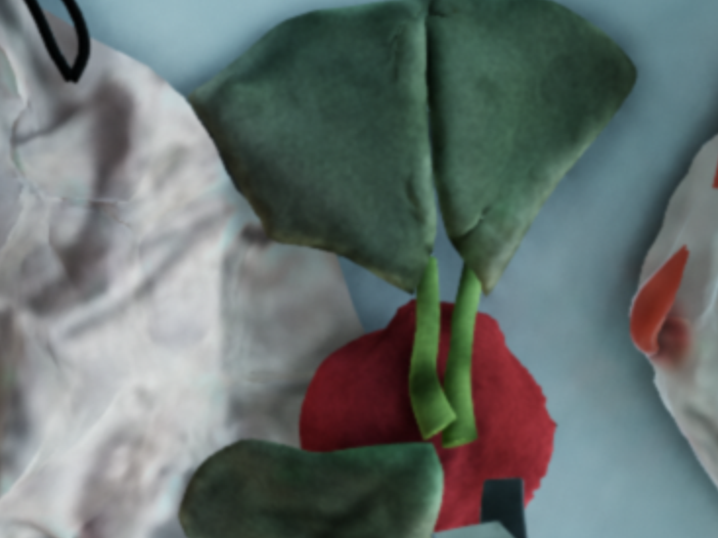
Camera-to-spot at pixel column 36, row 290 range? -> about 261 mm
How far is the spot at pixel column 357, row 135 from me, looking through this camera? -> about 262 mm
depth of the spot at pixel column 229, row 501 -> about 258 mm
